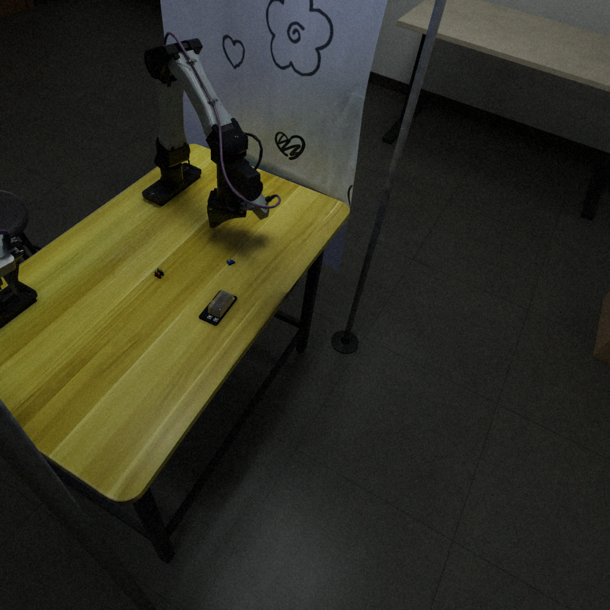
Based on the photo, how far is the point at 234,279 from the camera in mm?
1244

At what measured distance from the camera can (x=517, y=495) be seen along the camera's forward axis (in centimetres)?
171.5

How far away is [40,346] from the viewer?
1054 millimetres

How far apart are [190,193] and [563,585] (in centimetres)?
170.0

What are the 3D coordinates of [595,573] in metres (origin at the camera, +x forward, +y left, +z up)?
(1.572, -0.946, -0.876)

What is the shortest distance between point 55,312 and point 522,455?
1.660 metres

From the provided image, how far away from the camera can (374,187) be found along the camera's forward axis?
9.340 ft

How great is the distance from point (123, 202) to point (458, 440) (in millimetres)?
1441

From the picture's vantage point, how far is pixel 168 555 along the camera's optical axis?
55.72 inches

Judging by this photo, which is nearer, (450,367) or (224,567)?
(224,567)

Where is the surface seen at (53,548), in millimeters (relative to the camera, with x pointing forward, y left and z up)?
(1458, 760, -735)

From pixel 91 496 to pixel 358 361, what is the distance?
3.595 feet

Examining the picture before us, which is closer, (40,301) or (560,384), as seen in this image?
(40,301)

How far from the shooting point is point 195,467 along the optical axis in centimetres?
166.0

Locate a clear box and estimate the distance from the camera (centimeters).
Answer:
[221, 299], 114.7 centimeters

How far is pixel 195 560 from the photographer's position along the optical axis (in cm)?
147.7

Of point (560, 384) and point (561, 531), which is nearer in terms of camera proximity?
point (561, 531)

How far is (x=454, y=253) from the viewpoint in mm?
2535
